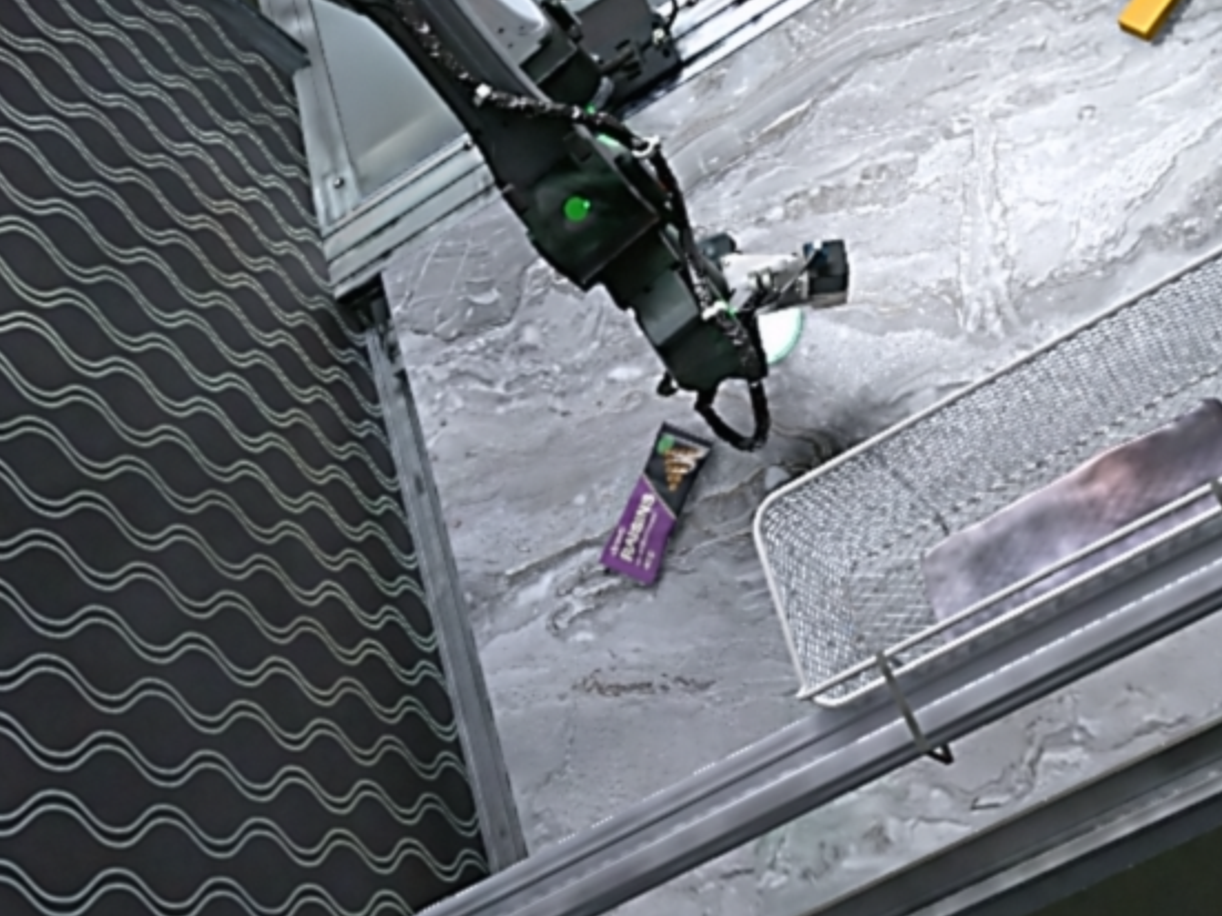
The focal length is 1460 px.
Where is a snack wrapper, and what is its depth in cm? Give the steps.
Pixel: (686, 453)
Edges: (623, 574), (688, 430)
Size in pixels = √((688 − 623)² + (574 − 430)²) = 158 px
Physical size ≈ 12.4 cm
Distance = focal length × physical size ÷ size in pixels = 1460 × 12.4 ÷ 158 = 114.6 cm
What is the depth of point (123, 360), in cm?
103.4
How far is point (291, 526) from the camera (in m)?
1.131
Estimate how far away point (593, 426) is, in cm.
121.5
